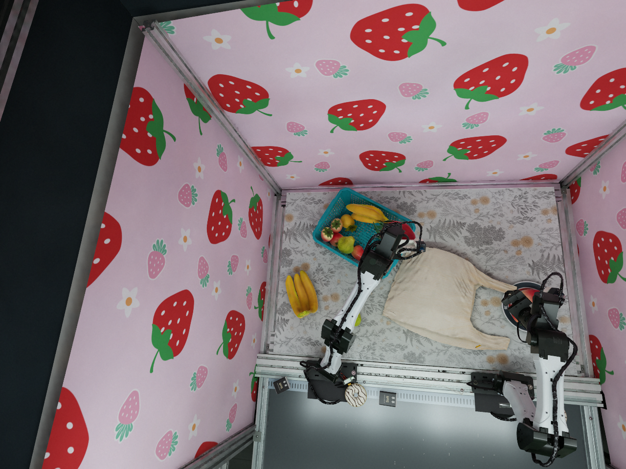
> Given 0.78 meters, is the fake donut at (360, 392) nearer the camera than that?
Nope.
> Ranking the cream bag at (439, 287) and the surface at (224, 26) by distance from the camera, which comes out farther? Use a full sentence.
Between the cream bag at (439, 287) and the surface at (224, 26), the more distant from the lens is the cream bag at (439, 287).
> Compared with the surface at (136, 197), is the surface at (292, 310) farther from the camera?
Yep.
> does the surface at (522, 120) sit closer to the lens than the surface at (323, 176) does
Yep.
